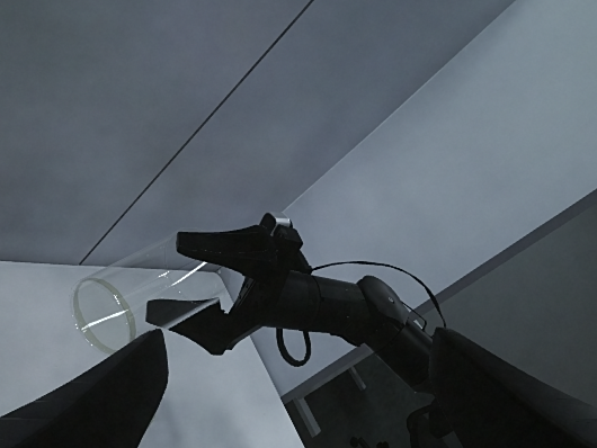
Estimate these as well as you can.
How big is the depth gap between the surface at (389, 182) and the surface at (356, 52)? Tell me briefly. 0.203 meters farther.
How big is the depth gap between the surface at (321, 136) and the surface at (78, 350)? Tell me briefly. 0.214 meters farther.
How big is the depth gap between the surface at (131, 220) and the surface at (483, 379)? Tell me briefly. 0.496 meters farther.
Is the surface at (62, 336) less than 0.7 meters away from where the picture was taken? Yes
How far is the surface at (483, 379) from the surface at (131, 220)? Tell me briefly. It comes to 0.619 meters.
